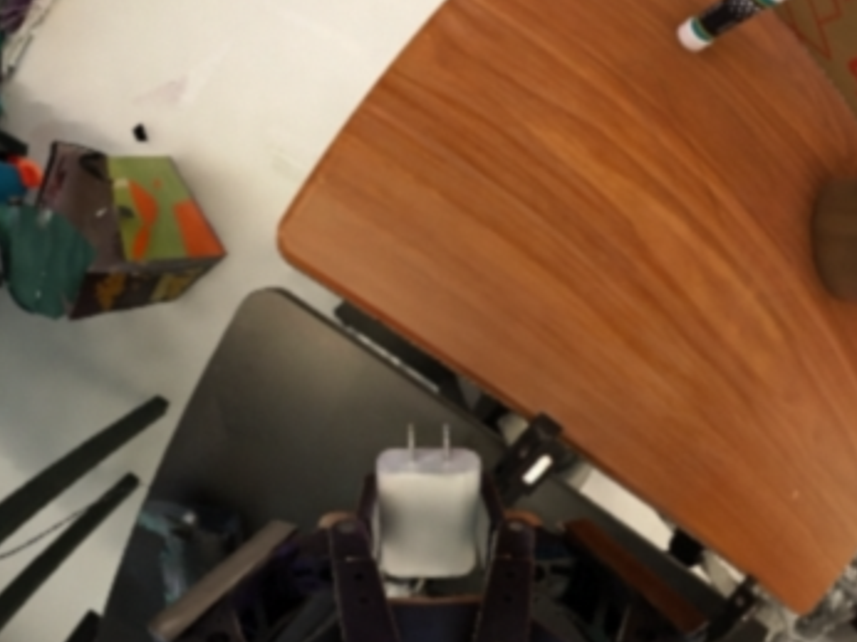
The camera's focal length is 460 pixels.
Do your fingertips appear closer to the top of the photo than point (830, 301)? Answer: no
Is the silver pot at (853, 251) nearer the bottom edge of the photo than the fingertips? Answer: no
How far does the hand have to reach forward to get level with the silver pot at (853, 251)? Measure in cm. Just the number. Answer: 2.5
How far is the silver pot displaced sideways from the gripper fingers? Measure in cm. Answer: right: 25.9
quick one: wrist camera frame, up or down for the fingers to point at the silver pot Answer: up
